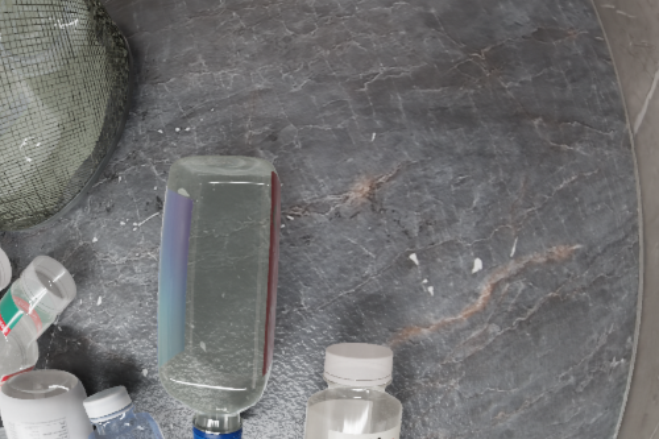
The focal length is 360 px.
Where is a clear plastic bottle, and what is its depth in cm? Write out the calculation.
Location: (212, 223)
Edge pixels: (158, 291), (276, 297)
Size in pixels = √((276 - 158)² + (297 - 291)²) = 118 px
Actual size ≈ 6.4 cm
Distance from the camera = focal length × actual size / size in pixels = 360 × 6.4 / 118 = 19.5 cm
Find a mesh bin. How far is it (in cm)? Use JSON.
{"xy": [123, 99], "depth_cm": 23.7}
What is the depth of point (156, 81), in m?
0.25
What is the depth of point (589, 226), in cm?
21.9
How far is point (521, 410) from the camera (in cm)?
21.6
